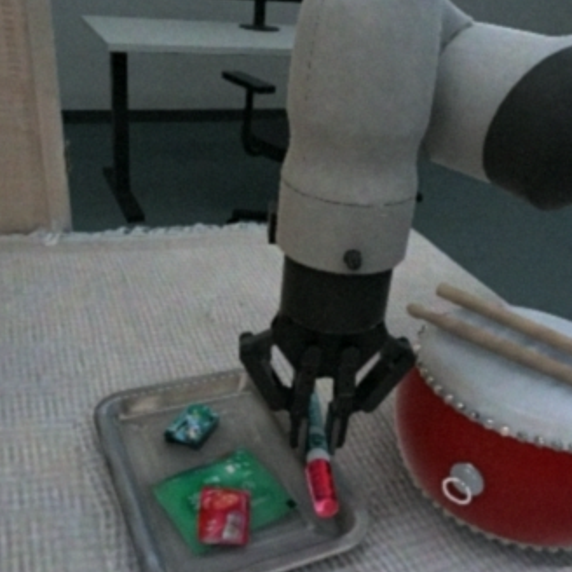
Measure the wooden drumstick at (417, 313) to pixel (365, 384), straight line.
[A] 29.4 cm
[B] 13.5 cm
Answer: B
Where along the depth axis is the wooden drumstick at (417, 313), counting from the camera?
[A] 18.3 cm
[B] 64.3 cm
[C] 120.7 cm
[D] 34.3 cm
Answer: B
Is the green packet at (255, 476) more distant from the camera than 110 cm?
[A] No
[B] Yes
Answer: A
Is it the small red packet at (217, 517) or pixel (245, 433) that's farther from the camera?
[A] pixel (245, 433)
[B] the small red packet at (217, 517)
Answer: A
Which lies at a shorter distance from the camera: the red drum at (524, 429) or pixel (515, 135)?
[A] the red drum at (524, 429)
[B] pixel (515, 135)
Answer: B
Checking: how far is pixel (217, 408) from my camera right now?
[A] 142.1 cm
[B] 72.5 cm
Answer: B
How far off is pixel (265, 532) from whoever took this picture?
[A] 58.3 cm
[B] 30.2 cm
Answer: A
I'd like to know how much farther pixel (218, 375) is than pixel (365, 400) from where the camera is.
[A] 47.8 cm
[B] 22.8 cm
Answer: B
